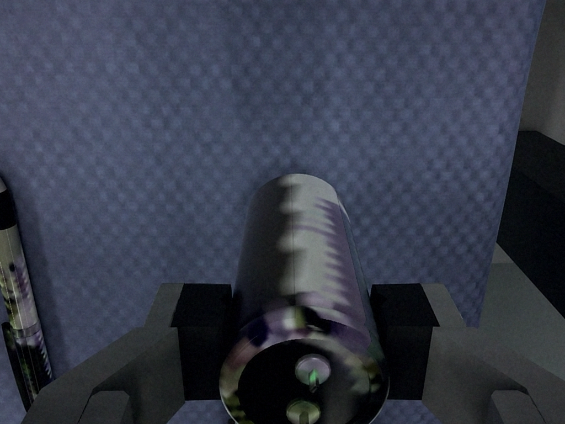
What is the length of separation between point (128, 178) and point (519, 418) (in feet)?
0.471

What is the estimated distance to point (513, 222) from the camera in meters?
0.806

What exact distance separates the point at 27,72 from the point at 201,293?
0.355 feet

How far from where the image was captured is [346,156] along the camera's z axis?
177mm

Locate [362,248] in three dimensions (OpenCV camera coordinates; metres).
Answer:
(0.030, 0.013, 0.191)

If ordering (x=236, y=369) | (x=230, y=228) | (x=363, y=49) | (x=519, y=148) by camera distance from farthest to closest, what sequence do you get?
(x=519, y=148)
(x=230, y=228)
(x=363, y=49)
(x=236, y=369)

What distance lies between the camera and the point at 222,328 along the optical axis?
93 millimetres

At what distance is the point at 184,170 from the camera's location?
177 millimetres

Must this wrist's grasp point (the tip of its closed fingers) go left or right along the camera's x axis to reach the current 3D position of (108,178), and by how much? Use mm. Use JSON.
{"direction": "left", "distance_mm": 65}

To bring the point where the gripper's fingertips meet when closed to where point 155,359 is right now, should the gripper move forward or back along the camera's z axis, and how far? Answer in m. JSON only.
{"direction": "back", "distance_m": 0.025}

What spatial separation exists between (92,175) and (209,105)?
4.9 centimetres

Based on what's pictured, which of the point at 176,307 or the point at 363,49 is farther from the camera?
the point at 363,49

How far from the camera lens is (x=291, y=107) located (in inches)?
6.68

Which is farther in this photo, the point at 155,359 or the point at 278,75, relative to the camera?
the point at 278,75

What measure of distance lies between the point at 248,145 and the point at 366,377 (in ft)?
0.336

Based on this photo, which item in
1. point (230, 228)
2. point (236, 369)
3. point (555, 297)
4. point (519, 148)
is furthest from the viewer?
point (519, 148)

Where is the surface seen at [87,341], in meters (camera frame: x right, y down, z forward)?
(-0.078, 0.052, 0.205)

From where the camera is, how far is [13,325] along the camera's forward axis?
192mm

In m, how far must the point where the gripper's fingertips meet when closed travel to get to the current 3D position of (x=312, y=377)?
0.028

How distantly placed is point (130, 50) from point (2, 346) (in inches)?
5.15

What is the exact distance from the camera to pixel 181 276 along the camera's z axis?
19.4 centimetres

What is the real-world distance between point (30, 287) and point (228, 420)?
10.0 cm

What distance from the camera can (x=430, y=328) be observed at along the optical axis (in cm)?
9.3

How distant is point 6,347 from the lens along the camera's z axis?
0.203 meters

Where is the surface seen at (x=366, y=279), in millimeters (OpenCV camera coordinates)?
(32, 26, 196)

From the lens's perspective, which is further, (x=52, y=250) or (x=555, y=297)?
(x=555, y=297)

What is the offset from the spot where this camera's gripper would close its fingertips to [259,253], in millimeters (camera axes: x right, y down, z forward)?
(-9, -12, -3)
